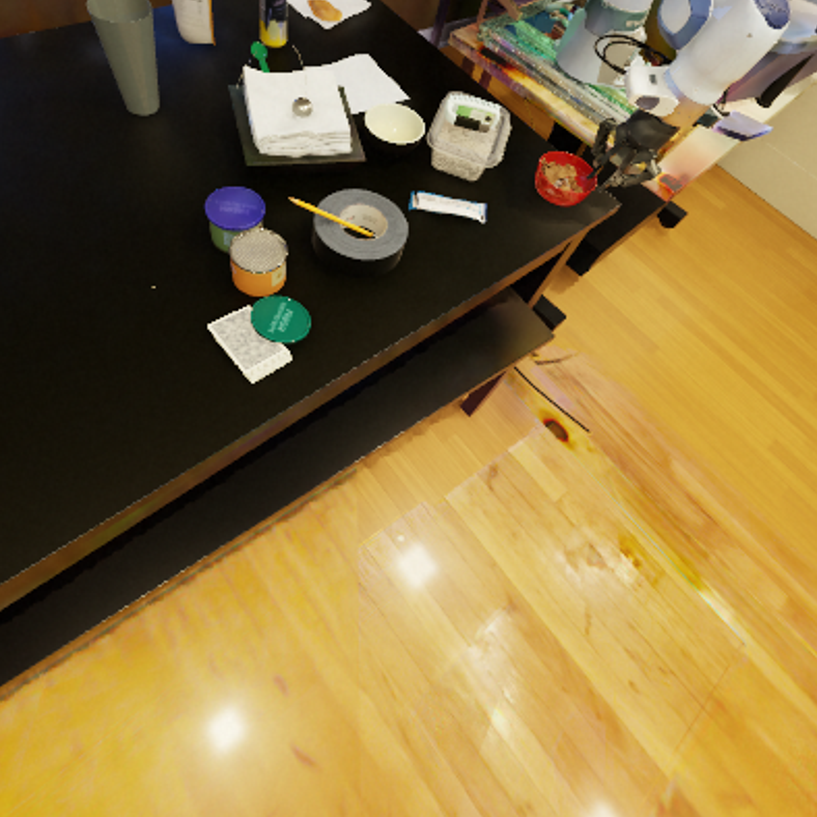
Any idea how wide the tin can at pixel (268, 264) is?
0.079 m

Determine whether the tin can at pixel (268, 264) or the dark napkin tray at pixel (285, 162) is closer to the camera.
The tin can

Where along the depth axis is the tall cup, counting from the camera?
0.878 m

